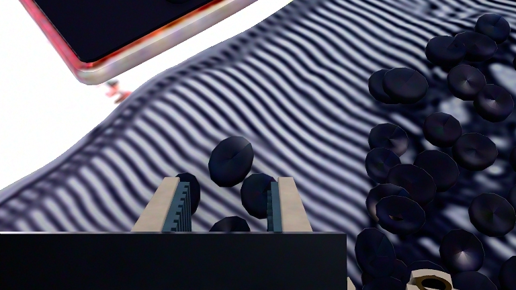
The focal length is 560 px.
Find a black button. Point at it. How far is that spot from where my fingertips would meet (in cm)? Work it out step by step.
Where the fingertips would meet: at (228, 214), depth ≈ 15.8 cm
Black button: at (498, 212), depth ≈ 17.3 cm
Forward = object depth - fingertip depth = 17.3 - 15.8 = 1.5 cm
Right of the fingertips ≈ 8.2 cm
Down from the fingertips ≈ 0.1 cm
Distance = √(forward² + right² + down²) = √(1.5² + 8.2² + 0.1²) = 8.3 cm
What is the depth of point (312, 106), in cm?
20.9
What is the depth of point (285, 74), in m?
0.218
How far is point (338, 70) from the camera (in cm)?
21.9
